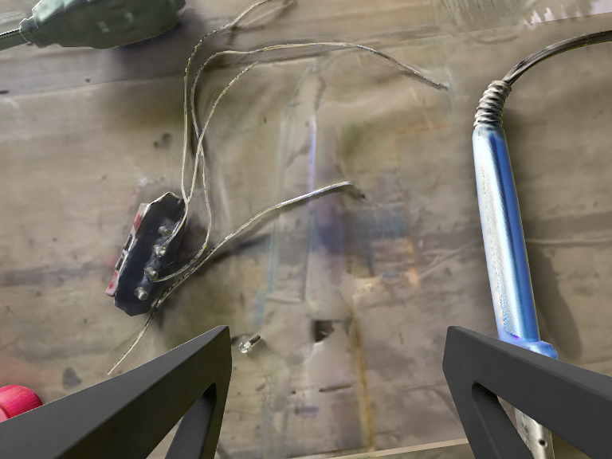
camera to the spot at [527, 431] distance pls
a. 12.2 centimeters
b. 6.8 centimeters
a.
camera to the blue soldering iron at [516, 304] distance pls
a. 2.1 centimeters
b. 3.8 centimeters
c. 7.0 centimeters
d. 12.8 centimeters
d.
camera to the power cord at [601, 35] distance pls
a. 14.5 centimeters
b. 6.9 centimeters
a.
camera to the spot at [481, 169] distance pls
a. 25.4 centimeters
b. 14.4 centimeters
b.
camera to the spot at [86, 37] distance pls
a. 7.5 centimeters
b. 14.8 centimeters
b.
